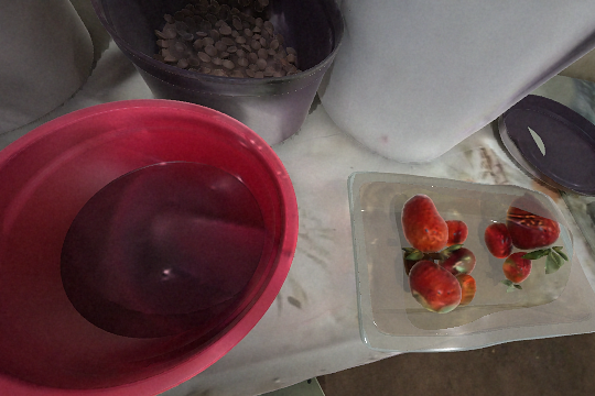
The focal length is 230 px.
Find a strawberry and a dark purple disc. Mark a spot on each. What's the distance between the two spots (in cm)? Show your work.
Strawberry: at (426, 229), depth ≈ 15.2 cm
Dark purple disc: at (574, 149), depth ≈ 29.6 cm
Offset in the image plane ≈ 27.2 cm
Depth offset = 29.6 − 15.2 = 14.4 cm
Distance = √(offset in the image plane² + depth offset²) = √(27.2² + 14.4²) = 30.8 cm
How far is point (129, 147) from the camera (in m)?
0.101
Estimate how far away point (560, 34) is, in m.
0.111
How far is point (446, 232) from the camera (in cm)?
15.7
